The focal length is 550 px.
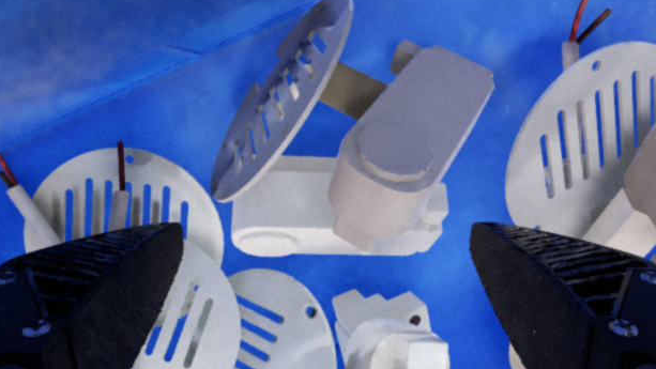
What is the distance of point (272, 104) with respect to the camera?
0.164 metres

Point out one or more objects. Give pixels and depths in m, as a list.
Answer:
- plastic component [429,112]: 0.164 m

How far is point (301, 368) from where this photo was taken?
0.183 meters

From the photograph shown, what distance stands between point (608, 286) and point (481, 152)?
0.338ft

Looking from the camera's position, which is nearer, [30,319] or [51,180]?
[30,319]

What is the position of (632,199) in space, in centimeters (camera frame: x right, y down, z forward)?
(9.9, 0.5, 18.1)

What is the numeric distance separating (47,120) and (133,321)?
0.087m

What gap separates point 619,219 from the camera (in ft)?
0.591

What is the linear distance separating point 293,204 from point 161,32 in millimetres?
83

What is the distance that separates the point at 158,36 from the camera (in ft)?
0.387

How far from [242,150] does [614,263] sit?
0.103 metres

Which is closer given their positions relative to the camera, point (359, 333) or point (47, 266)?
point (47, 266)

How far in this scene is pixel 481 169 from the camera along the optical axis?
8.53 inches

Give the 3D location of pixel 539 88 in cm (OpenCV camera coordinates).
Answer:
(8.1, -3.7, 21.1)

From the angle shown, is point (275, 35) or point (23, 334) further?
point (275, 35)

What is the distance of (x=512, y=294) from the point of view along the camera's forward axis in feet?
0.452

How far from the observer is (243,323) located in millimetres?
223

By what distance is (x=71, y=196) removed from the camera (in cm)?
20.6
